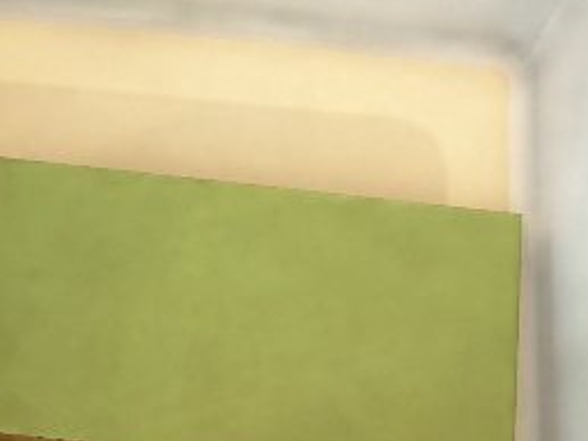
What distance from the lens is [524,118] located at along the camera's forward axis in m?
0.47

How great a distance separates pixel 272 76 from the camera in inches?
18.65

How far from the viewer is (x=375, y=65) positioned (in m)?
0.48

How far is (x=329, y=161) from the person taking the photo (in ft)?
1.51

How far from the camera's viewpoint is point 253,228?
41.4cm

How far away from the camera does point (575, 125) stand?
412mm

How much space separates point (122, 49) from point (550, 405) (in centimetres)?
23.9

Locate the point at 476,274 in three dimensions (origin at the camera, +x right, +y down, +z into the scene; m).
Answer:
(0.071, 0.021, 0.412)

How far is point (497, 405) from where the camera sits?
396 mm

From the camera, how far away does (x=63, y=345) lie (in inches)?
15.52

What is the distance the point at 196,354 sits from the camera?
1.298ft

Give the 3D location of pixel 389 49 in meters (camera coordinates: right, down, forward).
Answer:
(0.043, -0.078, 0.480)

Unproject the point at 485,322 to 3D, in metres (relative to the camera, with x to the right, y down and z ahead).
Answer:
(0.073, 0.039, 0.406)

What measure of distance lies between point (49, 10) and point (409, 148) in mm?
175
